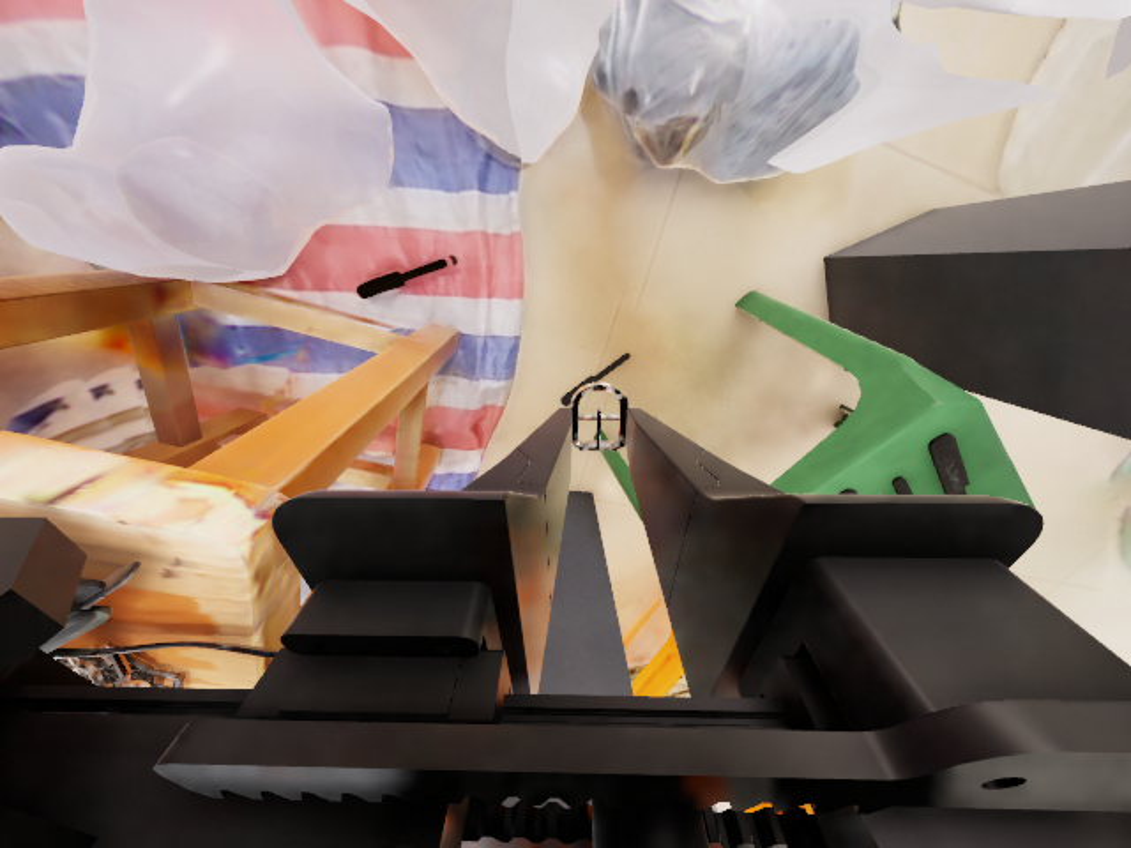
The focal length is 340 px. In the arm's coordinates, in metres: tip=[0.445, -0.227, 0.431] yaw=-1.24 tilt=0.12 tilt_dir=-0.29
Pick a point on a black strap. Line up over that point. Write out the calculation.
Black strap: at (400, 280)
Spot straight below the gripper: (558, 303)
Error right in the picture ≈ -0.201 m
Error up in the picture ≈ 0.034 m
Picture right, in the arm's axes = (cos(yaw), sin(yaw)) = (cos(-1.24), sin(-1.24)) = (0.325, -0.946)
Picture up, in the arm's axes = (-sin(yaw), cos(yaw)) = (0.946, 0.325)
Move = error right × picture right + error up × picture up = -0.201 × (0.325, -0.946) + 0.034 × (0.946, 0.325) = (-0.033, 0.201) m
New position = tip + move = (0.445, -0.227) + (-0.033, 0.201) = (0.412, -0.026) m
Distance to move = √((-0.033)² + 0.201²) = 0.204 m
Lined up already (within 0.02 m)? 0.204 ≥ 0.02, so no
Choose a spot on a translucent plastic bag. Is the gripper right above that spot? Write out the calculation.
Translucent plastic bag: at (255, 152)
Spot straight below the gripper: (558, 303)
Error right in the picture ≈ -0.260 m
Error up in the picture ≈ 0.138 m
Picture right, in the arm's axes = (cos(yaw), sin(yaw)) = (cos(-1.24), sin(-1.24)) = (0.325, -0.946)
Picture up, in the arm's axes = (-sin(yaw), cos(yaw)) = (0.946, 0.325)
Move = error right × picture right + error up × picture up = -0.260 × (0.325, -0.946) + 0.138 × (0.946, 0.325) = (0.046, 0.291) m
New position = tip + move = (0.445, -0.227) + (0.046, 0.291) = (0.491, 0.064) m
Distance to move = √(0.046² + 0.291²) = 0.295 m
Lined up (within 0.02 m)? 0.295 ≥ 0.02, so no
